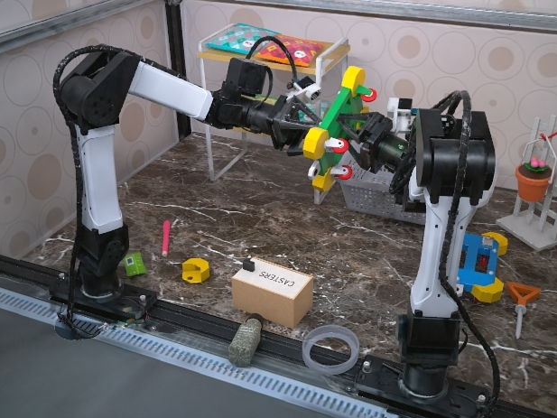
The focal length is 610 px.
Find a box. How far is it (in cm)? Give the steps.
Position in the image: (275, 303)
Edges: (231, 278), (312, 305)
Span in the image = sqrt((312 - 231)^2 + (305 - 278)^2) = 85 px
Actual span ≈ 16.1 cm
Distance = focal length * actual span / span in the image = 610 * 16.1 / 85 = 115.5 cm
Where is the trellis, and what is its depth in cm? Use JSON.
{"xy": [527, 230], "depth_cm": 136.8}
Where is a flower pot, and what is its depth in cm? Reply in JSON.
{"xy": [533, 188], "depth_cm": 126.9}
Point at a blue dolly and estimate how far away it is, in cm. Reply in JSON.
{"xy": [494, 246], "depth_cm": 122.7}
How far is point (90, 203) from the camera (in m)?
1.032
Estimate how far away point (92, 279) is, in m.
1.092
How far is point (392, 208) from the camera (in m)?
1.385
